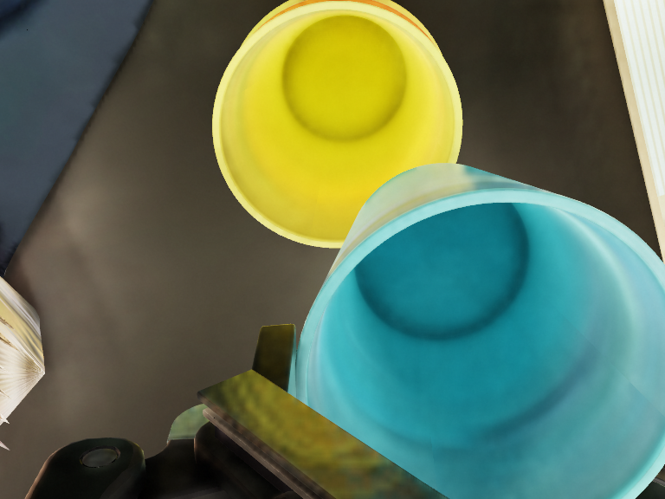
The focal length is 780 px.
How far is the yellow cup at (353, 82) from the fingertips, broken down into sideways, up-down and forward-back (cm)? Left: 2.2cm / up: 3.9cm / forward: 16.7cm
